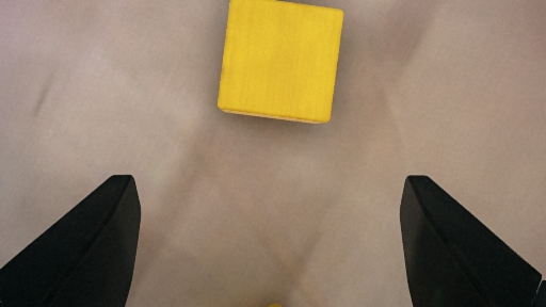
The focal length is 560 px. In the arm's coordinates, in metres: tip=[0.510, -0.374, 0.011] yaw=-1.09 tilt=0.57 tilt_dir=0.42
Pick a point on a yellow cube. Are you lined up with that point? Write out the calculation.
Yellow cube: at (269, 77)
Where the gripper would land: (262, 175)
Gap right in the image ≈ 0.001 m
Gap up in the image ≈ 0.029 m
Image right, in the arm's axes = (cos(yaw), sin(yaw)) = (cos(-1.09), sin(-1.09)) = (0.462, -0.887)
Image up, in the arm's axes = (-sin(yaw), cos(yaw)) = (0.887, 0.462)
Move = gap right × image right + gap up × image up = 0.001 × (0.462, -0.887) + 0.029 × (0.887, 0.462) = (0.026, 0.013) m
New position = tip + move = (0.510, -0.374) + (0.026, 0.013) = (0.536, -0.361) m
Length of the move = √(0.026² + 0.013²) = 0.029 m
Lined up (within 0.02 m)? 0.029 ≥ 0.02, so no
